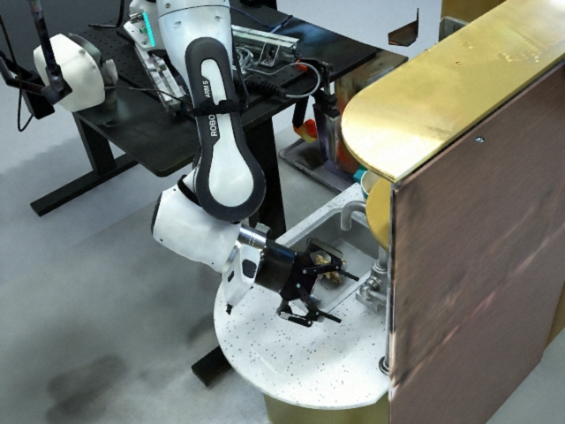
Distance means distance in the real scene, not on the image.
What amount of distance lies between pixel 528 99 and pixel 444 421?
722 millimetres

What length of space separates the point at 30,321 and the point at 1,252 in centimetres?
37.4

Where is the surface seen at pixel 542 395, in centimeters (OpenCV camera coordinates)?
(65.2, 46.0, 161.3)

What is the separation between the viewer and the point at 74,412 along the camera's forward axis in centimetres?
170.1

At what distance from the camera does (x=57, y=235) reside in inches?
88.25

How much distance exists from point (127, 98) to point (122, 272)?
832mm

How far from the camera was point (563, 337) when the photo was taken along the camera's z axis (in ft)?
5.69

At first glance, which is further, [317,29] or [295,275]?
[317,29]

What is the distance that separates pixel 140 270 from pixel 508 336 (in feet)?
3.87

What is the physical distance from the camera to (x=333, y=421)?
130.6 centimetres

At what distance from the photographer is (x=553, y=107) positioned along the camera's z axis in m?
0.96

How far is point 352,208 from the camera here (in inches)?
42.43

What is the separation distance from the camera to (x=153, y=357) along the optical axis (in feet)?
5.95

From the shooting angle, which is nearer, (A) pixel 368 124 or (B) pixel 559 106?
(A) pixel 368 124

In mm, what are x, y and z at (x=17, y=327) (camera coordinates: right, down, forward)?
(-802, 348, 1943)

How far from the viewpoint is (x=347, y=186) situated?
2.29 meters

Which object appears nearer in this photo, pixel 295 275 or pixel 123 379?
pixel 295 275
